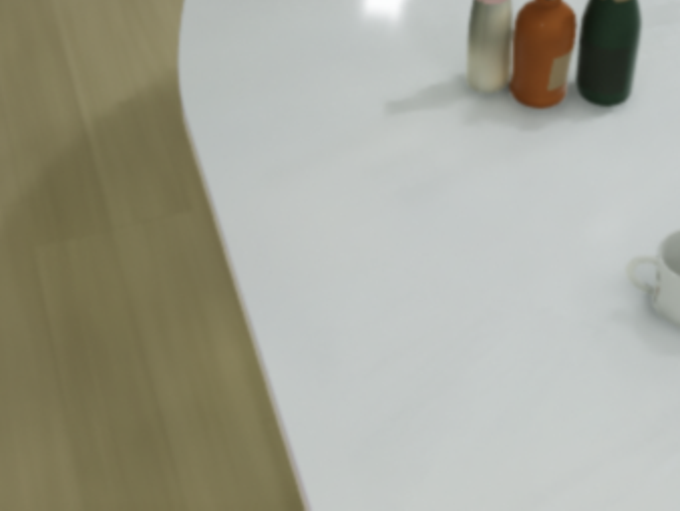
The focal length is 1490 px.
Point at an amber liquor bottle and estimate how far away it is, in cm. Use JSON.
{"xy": [536, 29], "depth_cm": 213.0}
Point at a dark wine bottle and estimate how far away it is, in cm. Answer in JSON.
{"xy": [616, 1], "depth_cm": 210.4}
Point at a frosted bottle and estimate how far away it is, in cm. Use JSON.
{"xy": [483, 19], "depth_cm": 216.6}
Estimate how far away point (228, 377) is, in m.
3.04
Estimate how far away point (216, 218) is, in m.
2.09
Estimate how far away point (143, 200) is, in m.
3.46
